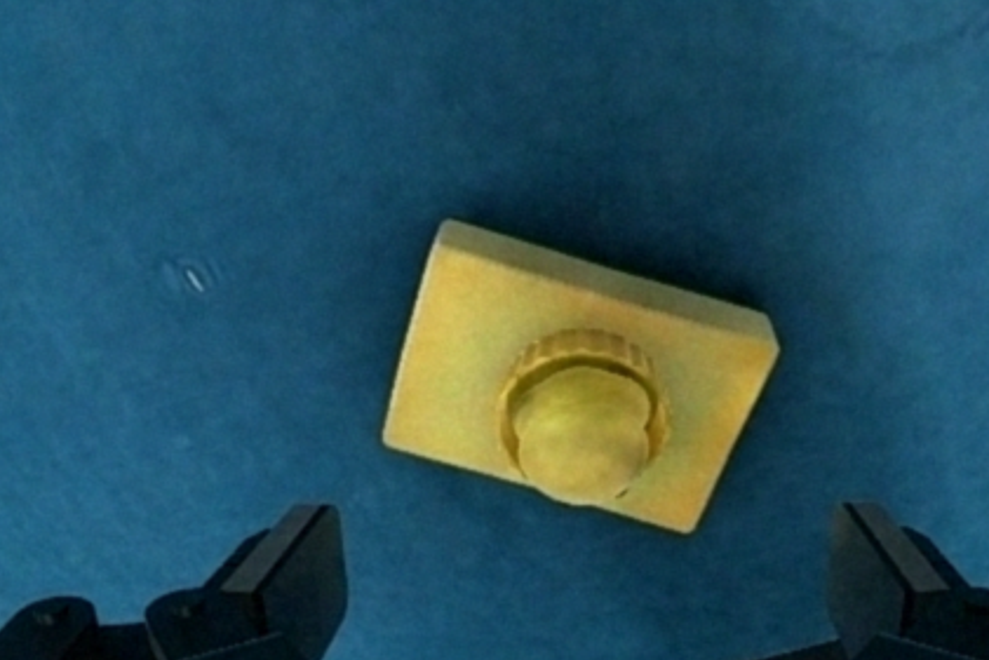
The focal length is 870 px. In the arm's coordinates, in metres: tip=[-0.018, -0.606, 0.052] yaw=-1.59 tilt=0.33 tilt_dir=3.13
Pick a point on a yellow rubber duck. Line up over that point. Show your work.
Yellow rubber duck: pixel (600, 433)
Spot straight below the gripper: (587, 314)
Error right in the image: about 0.002 m
Error up in the image: about -0.015 m
Image right, in the arm's axes = (cos(yaw), sin(yaw)) = (cos(-1.59), sin(-1.59)) = (-0.019, -1.000)
Image up, in the arm's axes = (-sin(yaw), cos(yaw)) = (1.000, -0.019)
Move = error right * image right + error up * image up = 0.002 * (-0.019, -1.000) + (-0.015) * (1.000, -0.019) = (-0.015, -0.002) m
Goal = tip + move = (-0.018, -0.606) + (-0.015, -0.002) = (-0.033, -0.608) m
Length of the move = sqrt((-0.015)^2 + (-0.002)^2) = 0.015 m
Lined up to begin with (within 0.02 m)? 0.015 < 0.02, so yes
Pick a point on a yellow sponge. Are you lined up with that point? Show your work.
Yellow sponge: pixel (708, 393)
Spot straight below the gripper: (587, 314)
Error right in the image: about 0.032 m
Error up in the image: about -0.024 m
Image right, in the arm's axes = (cos(yaw), sin(yaw)) = (cos(-1.59), sin(-1.59)) = (-0.019, -1.000)
Image up, in the arm's axes = (-sin(yaw), cos(yaw)) = (1.000, -0.019)
Move = error right * image right + error up * image up = 0.032 * (-0.019, -1.000) + (-0.024) * (1.000, -0.019) = (-0.025, -0.032) m
Goal = tip + move = (-0.018, -0.606) + (-0.025, -0.032) = (-0.043, -0.638) m
Length of the move = sqrt((-0.025)^2 + (-0.032)^2) = 0.041 m
Lined up (within 0.02 m)? 0.041 >= 0.02, so no
